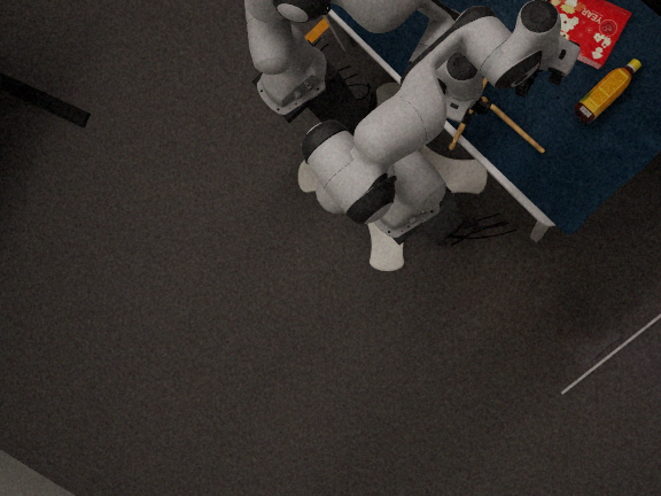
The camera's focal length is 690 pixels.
Report the point-to-point distance between the yellow drink bottle at (614,82) and pixel (490,231). 0.91 m.
Report the point-to-point distance between pixel (80,192) and pixel (425,150). 1.51 m.
Report the point-to-point distance between pixel (105,160) and pixel (387,296). 1.37 m.
Report the point-to-point distance between pixel (352,176) and pixel (327,381). 1.58 m.
Of the yellow drink bottle at (614,82) and pixel (352,176), which lies nearer to the camera? Pixel (352,176).
